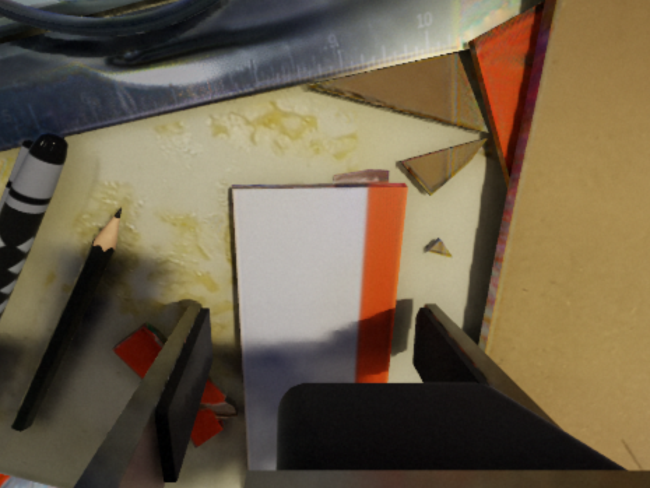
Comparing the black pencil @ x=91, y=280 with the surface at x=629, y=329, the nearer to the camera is the black pencil @ x=91, y=280.
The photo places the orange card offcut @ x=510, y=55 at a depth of 0.089 m.
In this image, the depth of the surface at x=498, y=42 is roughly 0.087 m.
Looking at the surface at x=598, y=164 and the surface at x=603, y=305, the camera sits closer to the surface at x=598, y=164.
